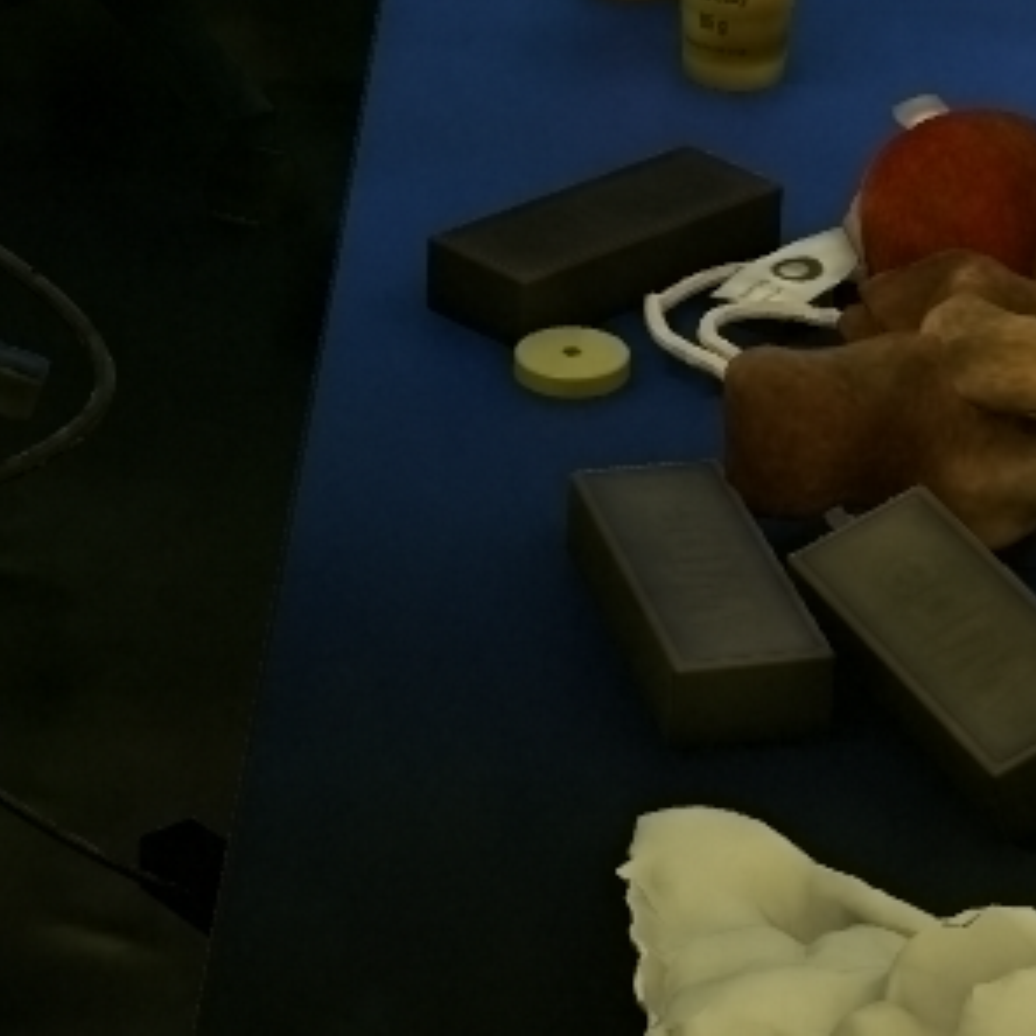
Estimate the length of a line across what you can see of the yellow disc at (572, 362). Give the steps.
Physical span ≈ 3.8 cm
Endpoints: (515, 362), (629, 362)
Span in pixels = 629 − 515 = 114 px
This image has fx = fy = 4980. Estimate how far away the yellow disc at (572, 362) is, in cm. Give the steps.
Distance = focal length × physical span / span in pixels = 4980 × 3.8 / 114 = 166.0 cm
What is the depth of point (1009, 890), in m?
1.374
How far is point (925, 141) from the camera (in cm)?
168.9
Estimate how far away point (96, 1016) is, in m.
2.573
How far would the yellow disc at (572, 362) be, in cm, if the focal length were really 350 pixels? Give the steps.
Distance = focal length × physical span / span in pixels = 350 × 3.8 / 114 = 11.7 cm
